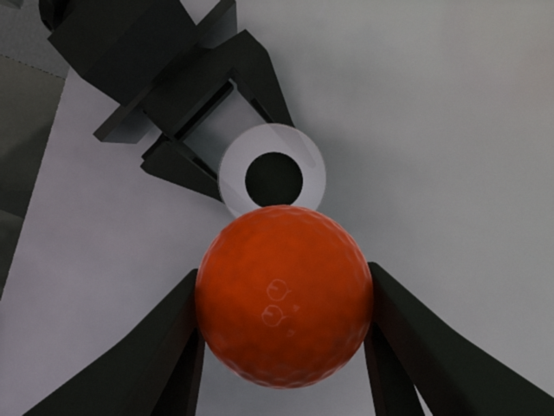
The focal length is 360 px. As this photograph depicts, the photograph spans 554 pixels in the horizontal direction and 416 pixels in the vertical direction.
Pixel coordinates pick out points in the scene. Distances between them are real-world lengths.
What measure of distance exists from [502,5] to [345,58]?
0.127 m

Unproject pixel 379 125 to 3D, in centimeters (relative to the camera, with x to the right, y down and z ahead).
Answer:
(8.1, -6.5, 28.4)

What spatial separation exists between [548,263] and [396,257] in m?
0.123

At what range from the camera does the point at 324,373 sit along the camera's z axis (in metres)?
0.075

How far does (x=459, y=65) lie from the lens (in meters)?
0.281

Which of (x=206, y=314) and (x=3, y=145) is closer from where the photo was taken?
(x=206, y=314)

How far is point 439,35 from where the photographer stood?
0.917 ft

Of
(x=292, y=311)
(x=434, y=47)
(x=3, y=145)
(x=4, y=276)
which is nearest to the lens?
(x=292, y=311)

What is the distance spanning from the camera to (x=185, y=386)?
0.083 metres

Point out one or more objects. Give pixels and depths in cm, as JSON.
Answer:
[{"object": "orange golf ball", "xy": [253, 301], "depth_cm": 7.0}]

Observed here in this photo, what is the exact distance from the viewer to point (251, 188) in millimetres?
284

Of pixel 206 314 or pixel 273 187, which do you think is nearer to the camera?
pixel 206 314

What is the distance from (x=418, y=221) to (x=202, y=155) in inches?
7.06

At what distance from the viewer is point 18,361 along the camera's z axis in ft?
0.964

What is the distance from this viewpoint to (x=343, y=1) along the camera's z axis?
0.277 meters

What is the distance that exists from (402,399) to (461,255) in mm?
245

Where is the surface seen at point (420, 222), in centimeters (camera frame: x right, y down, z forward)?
(11.5, 1.1, 28.9)

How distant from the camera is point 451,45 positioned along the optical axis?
0.280 metres
